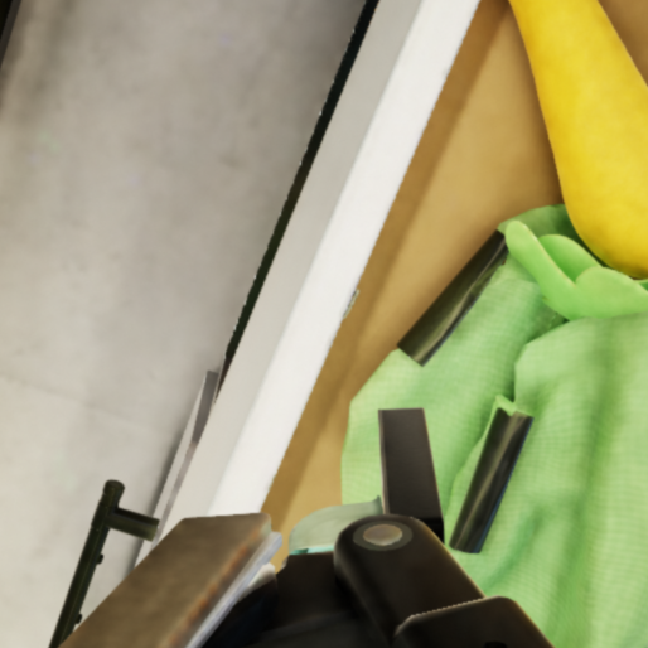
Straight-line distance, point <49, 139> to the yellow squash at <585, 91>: 590 mm.
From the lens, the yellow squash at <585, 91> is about 298 mm away.
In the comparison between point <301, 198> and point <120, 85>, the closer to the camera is point <301, 198>.
